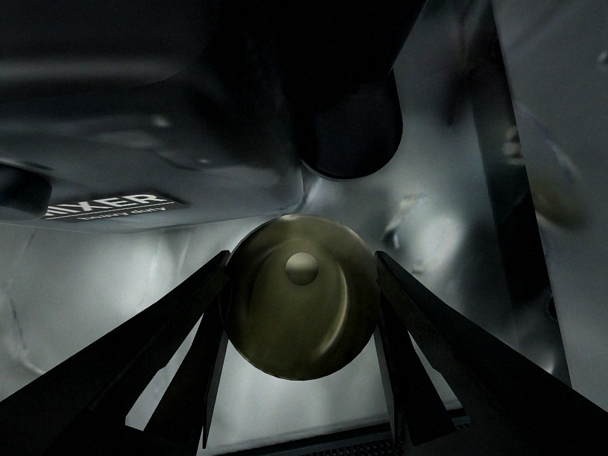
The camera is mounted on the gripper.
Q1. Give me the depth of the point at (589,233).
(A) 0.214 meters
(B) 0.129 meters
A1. B

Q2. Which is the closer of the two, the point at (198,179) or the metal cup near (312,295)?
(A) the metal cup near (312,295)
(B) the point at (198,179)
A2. B

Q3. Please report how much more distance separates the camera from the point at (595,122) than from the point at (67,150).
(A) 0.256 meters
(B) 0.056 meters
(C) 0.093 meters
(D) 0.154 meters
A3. B

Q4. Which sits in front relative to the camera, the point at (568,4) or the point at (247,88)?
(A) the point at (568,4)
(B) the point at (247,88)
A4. B

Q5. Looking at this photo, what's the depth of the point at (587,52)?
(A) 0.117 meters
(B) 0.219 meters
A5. A

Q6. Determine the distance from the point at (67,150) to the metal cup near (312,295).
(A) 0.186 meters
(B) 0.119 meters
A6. B

